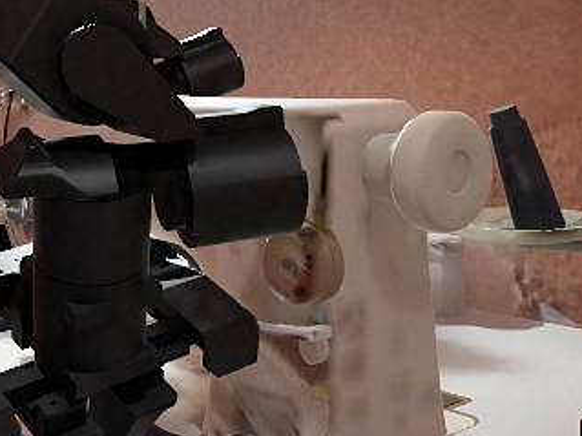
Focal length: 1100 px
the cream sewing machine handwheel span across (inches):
3.0
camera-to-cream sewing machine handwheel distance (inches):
24.0
